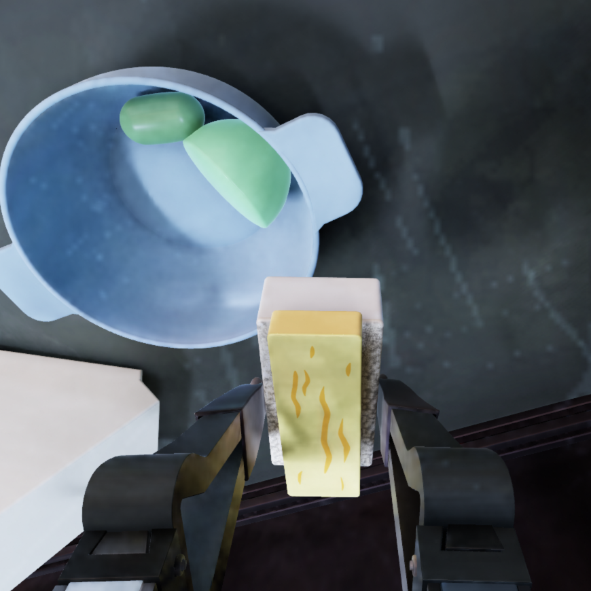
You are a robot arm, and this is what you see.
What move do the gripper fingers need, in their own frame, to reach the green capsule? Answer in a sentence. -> In the tool frame, the green capsule is offset from the fingertips by 7.4 cm to the left, 9.2 cm up and 5.3 cm forward.
